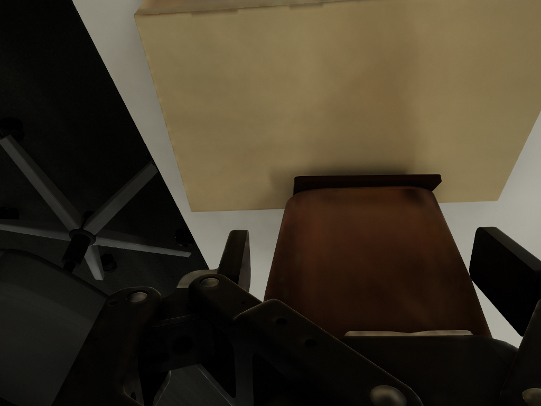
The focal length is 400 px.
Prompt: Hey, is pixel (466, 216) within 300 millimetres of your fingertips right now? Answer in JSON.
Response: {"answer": true}

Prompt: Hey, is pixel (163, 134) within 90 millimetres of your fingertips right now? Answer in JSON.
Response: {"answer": false}

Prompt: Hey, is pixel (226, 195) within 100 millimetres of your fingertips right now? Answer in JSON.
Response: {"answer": true}

